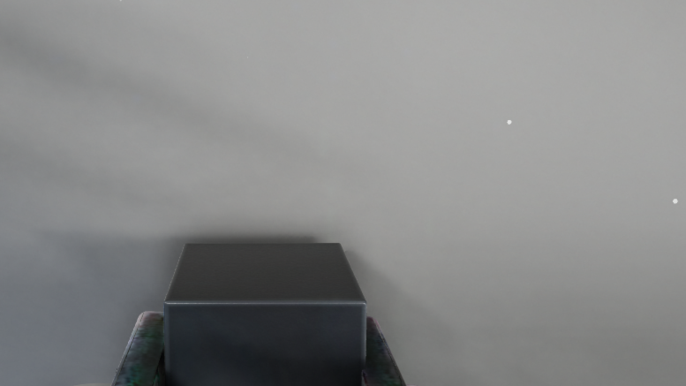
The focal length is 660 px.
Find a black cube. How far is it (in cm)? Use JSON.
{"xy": [244, 351], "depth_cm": 11.5}
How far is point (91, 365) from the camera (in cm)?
15.8
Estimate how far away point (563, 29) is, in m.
0.151
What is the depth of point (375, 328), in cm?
13.3
